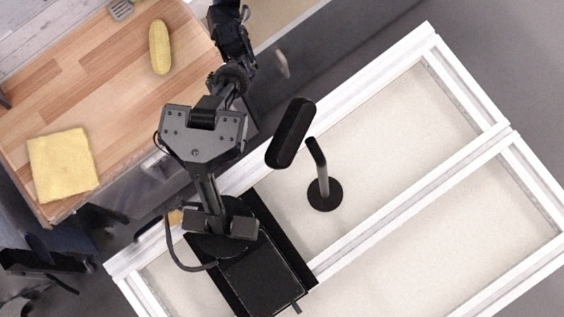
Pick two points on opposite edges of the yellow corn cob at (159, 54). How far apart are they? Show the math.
Real size ≈ 9.1 cm
Endpoints: (157, 19), (161, 74)
Size in the image = √((161 − 157)² + (74 − 19)²) = 55 px
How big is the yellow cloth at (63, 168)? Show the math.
Real size ≈ 11.1 cm
Endpoints: (54, 132), (70, 196)
Size in the image = √((70 − 54)² + (196 − 132)²) = 66 px
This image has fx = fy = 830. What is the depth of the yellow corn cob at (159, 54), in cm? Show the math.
Distance = focal length × real size ÷ size in the image = 830 × 9.1 ÷ 55 = 137.3 cm
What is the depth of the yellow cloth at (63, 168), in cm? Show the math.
Distance = focal length × real size ÷ size in the image = 830 × 11.1 ÷ 66 = 139.6 cm
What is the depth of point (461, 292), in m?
1.325
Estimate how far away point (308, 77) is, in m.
1.848
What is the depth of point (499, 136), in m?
1.312
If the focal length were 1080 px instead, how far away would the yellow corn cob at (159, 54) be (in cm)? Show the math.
Distance = focal length × real size ÷ size in the image = 1080 × 9.1 ÷ 55 = 178.7 cm
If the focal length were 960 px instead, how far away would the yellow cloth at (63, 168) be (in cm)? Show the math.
Distance = focal length × real size ÷ size in the image = 960 × 11.1 ÷ 66 = 161.5 cm
